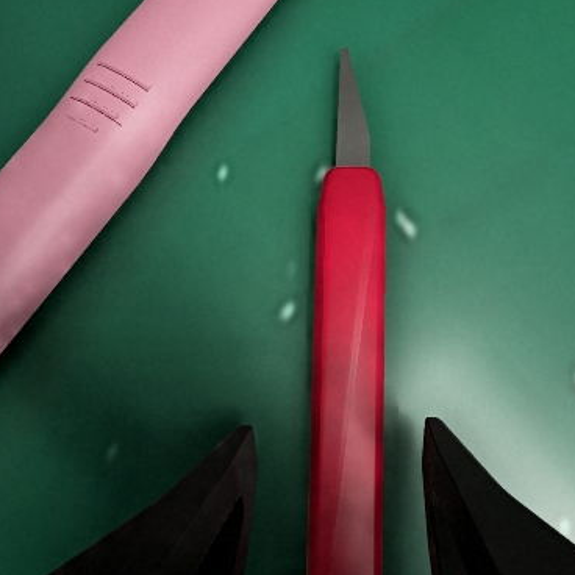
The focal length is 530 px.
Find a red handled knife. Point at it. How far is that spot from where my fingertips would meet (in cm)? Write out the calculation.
Where the fingertips would meet: pixel (338, 444), depth ≈ 11.8 cm
Red handled knife: pixel (333, 455), depth ≈ 12.0 cm
Ahead = object depth - fingertip depth = 12.0 - 11.8 = 0.2 cm
Right of the fingertips ≈ -0.1 cm
Down from the fingertips ≈ 0.3 cm
Total distance = √(ahead² + right² + down²) = √(0.2² + (-0.1)² + 0.3²) = 0.4 cm
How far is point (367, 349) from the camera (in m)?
0.126
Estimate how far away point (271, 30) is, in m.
0.155
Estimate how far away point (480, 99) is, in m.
0.150
